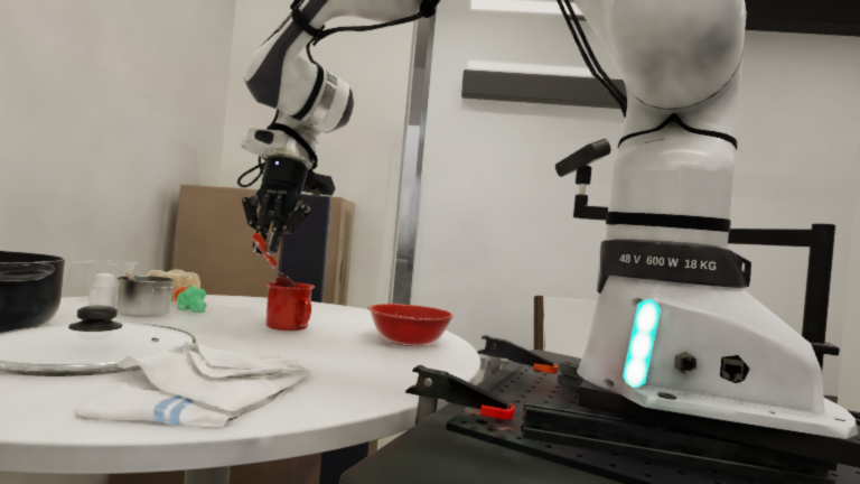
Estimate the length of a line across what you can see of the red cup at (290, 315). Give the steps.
Physical size ≈ 7.9 cm
Edges: (290, 288), (290, 330)
Size in the image = 330 − 288 = 42 px
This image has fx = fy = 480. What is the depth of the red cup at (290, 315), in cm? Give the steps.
Depth = focal length × physical size / size in the image = 480 × 7.9 / 42 = 90.3 cm
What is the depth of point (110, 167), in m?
1.373
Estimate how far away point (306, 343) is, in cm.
80.3
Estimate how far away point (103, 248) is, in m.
1.375
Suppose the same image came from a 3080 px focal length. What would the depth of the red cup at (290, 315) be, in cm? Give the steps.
Depth = focal length × physical size / size in the image = 3080 × 7.9 / 42 = 579.3 cm
